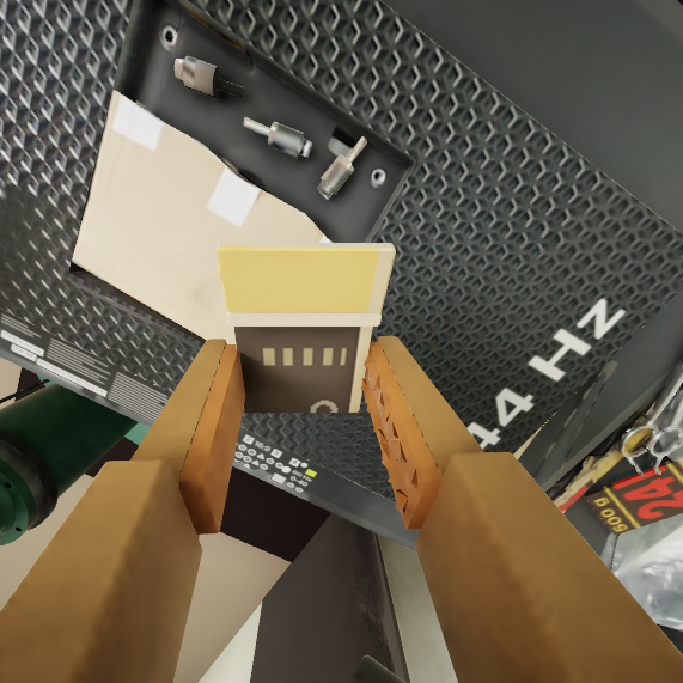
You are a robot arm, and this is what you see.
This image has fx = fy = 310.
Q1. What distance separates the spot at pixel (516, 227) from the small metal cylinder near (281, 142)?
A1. 106 mm

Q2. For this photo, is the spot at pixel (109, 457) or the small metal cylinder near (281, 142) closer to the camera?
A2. The small metal cylinder near (281, 142)

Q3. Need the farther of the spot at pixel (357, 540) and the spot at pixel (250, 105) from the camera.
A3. The spot at pixel (357, 540)

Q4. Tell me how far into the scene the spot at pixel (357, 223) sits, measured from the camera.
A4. 155 mm

